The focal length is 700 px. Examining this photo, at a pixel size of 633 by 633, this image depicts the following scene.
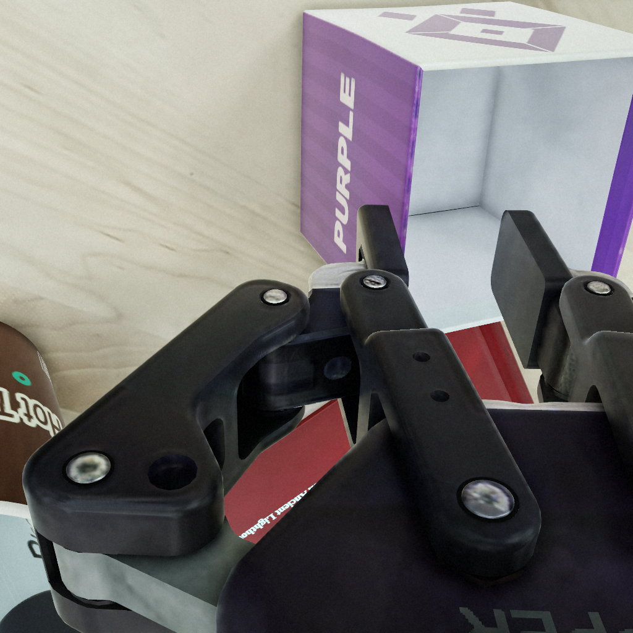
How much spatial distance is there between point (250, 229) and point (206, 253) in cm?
1.9

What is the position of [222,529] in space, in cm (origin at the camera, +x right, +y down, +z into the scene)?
(-1.2, 2.7, 8.8)

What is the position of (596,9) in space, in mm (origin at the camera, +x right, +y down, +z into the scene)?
(108, -118, 269)

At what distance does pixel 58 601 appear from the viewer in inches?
3.65

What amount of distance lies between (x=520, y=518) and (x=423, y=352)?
0.03 metres

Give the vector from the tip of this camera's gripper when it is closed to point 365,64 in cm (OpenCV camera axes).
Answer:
(-1.7, -5.1, 1.8)

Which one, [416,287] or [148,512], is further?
[416,287]

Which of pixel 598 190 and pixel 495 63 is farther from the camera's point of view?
pixel 598 190

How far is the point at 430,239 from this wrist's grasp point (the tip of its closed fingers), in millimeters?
92

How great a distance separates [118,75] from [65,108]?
0.77 inches

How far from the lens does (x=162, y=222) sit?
0.25 m

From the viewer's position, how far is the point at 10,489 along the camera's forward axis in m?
0.16

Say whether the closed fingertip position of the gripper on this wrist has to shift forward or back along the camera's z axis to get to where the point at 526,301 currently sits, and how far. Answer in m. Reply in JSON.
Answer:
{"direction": "back", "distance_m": 0.025}

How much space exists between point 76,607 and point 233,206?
182 millimetres

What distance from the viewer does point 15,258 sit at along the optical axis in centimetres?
23.6

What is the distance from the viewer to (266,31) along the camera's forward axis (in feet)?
0.75

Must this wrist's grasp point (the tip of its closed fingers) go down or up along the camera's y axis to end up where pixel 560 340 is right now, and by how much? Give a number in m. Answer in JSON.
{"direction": "down", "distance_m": 0.023}

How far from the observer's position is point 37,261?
0.784 feet

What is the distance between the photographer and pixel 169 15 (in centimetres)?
21.5

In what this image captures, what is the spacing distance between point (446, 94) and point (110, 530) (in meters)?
0.22

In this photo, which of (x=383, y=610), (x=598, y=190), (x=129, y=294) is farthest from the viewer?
(x=129, y=294)

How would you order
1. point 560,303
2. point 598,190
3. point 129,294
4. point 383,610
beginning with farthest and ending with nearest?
point 129,294, point 598,190, point 560,303, point 383,610

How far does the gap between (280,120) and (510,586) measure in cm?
19.9

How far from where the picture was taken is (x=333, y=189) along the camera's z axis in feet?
0.75

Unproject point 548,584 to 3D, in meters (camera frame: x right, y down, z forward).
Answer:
(0.025, 0.029, 0.076)

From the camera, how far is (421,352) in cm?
10.0
